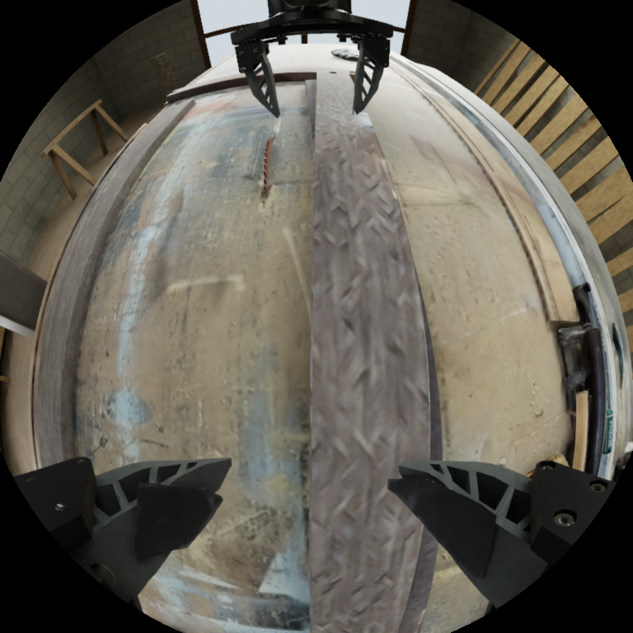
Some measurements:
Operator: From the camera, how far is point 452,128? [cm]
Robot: 30.3
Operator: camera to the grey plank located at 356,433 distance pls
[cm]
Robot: 11.5
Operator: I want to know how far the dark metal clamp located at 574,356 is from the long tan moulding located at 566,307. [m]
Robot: 0.062
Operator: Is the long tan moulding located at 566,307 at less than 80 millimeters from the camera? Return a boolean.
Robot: false
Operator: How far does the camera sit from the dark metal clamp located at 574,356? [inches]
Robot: 6.1
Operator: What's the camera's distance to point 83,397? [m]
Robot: 0.148
